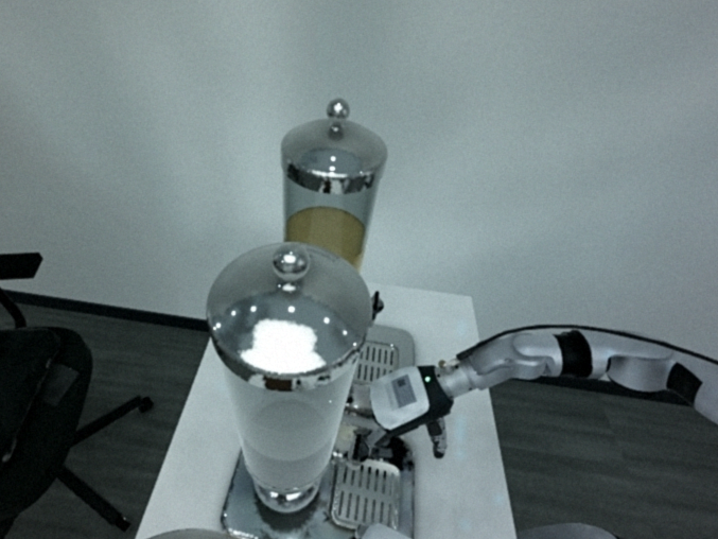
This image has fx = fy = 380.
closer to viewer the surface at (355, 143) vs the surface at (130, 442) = The surface at (355, 143)
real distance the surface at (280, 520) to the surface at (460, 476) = 32.3 cm
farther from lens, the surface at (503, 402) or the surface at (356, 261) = The surface at (503, 402)
